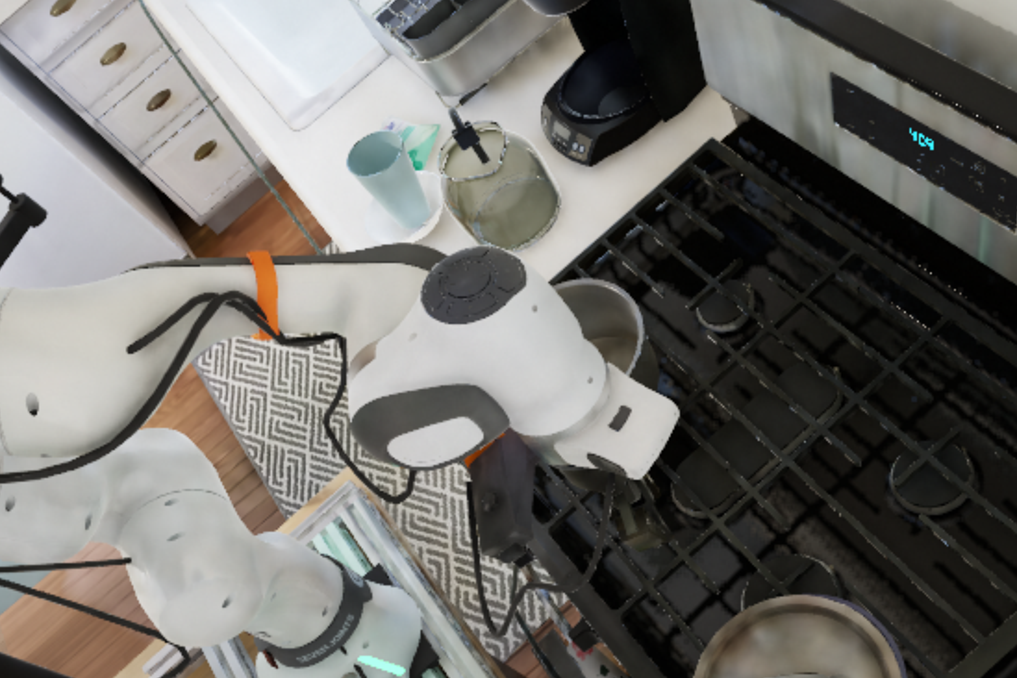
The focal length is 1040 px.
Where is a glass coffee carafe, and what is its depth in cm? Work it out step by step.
Pixel: (484, 169)
Opposite edges: (437, 166), (559, 209)
Apparent size = √((559 - 437)² + (209 - 166)²) = 129 px
Actual size ≈ 17.6 cm
Depth = focal length · actual size / apparent size = 1040 · 17.6 / 129 = 141.9 cm
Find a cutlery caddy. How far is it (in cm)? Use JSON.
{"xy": [451, 15], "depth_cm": 150.8}
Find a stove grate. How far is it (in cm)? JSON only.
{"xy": [645, 669], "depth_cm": 107.8}
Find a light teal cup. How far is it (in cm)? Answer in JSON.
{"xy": [369, 158], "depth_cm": 151.2}
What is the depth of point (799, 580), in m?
1.097
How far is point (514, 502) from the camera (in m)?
0.804
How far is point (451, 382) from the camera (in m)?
0.707
